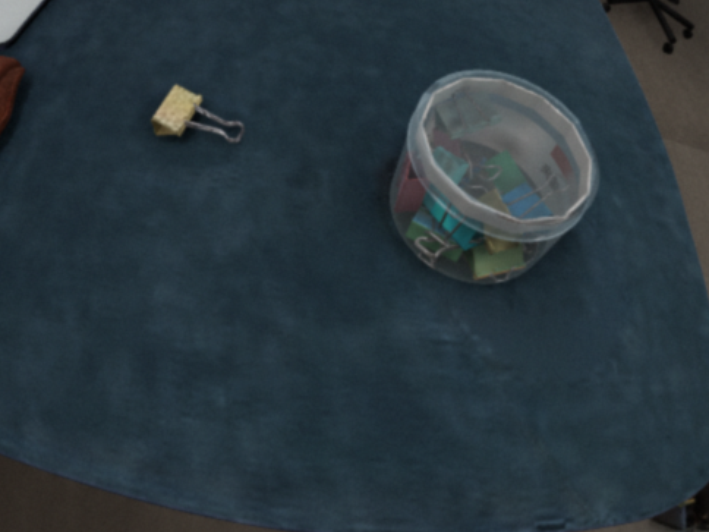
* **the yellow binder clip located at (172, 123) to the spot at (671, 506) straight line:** 37cm.
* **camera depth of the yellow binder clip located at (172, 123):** 27cm.
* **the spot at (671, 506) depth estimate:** 21cm.
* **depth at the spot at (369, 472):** 21cm.
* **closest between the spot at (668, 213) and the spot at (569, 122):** The spot at (569, 122).
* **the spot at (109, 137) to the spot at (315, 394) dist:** 20cm.
